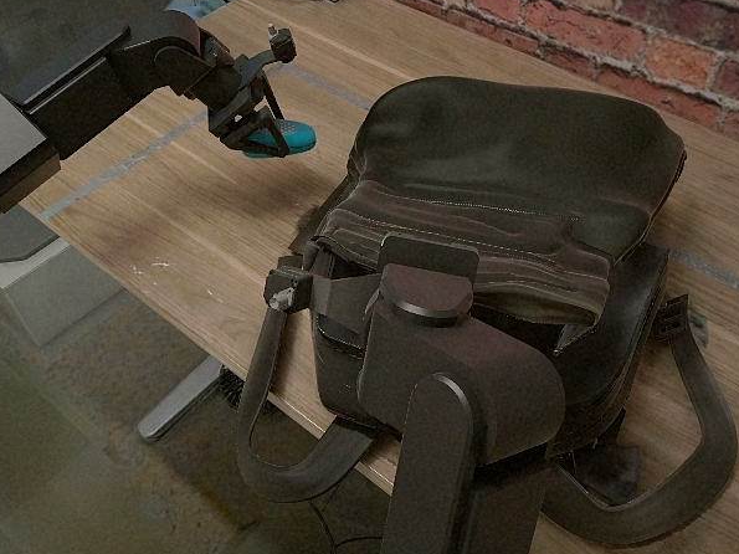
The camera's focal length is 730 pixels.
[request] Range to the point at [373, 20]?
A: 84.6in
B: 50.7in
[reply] B: 50.7in
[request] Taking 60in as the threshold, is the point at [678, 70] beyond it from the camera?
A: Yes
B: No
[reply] B: No
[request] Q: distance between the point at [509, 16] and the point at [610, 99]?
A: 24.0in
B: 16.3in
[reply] B: 16.3in
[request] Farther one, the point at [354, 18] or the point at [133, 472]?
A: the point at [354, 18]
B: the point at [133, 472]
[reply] B: the point at [133, 472]
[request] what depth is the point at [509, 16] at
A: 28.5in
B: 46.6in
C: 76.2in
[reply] B: 46.6in
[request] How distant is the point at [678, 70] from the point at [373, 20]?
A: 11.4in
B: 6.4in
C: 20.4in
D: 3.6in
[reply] C: 20.4in
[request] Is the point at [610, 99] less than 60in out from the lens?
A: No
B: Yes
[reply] B: Yes
